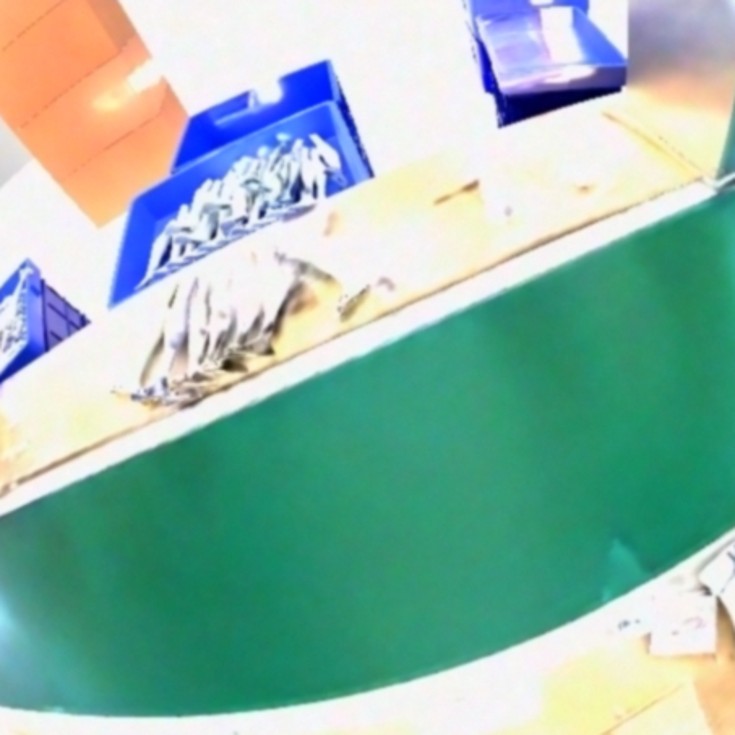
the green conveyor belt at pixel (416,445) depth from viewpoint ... 50.3 centimeters
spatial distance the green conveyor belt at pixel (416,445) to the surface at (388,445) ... 3.2 centimeters
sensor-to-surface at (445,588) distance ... 41.9 centimeters
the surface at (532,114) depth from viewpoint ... 117.8 centimeters
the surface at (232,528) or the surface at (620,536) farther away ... the surface at (232,528)
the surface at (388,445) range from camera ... 51.3 centimeters
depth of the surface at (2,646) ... 52.1 centimeters
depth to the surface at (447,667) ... 37.9 centimeters
